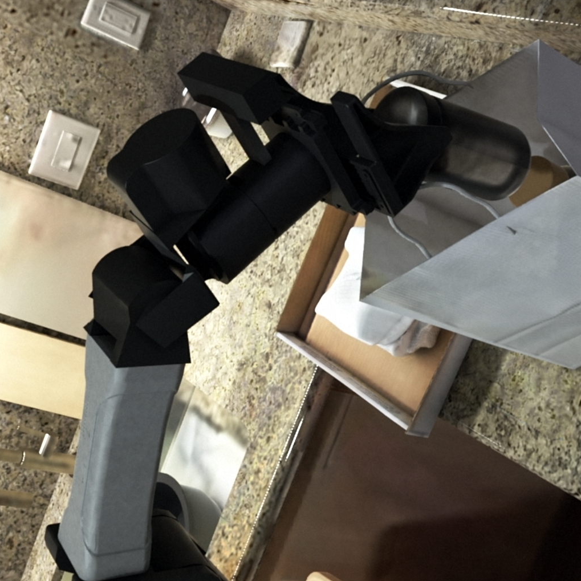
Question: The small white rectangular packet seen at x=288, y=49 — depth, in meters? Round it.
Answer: 1.7 m.

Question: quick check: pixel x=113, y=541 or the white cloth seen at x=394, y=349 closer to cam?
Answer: Pixel x=113, y=541.

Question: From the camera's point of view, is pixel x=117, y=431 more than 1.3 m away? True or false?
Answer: False.

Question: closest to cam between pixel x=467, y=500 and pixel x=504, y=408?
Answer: Pixel x=504, y=408.

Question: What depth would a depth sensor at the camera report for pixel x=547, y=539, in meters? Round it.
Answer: 1.9 m.

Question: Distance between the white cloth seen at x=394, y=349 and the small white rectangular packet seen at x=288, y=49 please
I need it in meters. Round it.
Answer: 0.6 m.

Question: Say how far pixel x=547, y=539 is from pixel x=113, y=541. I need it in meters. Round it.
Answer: 1.4 m.

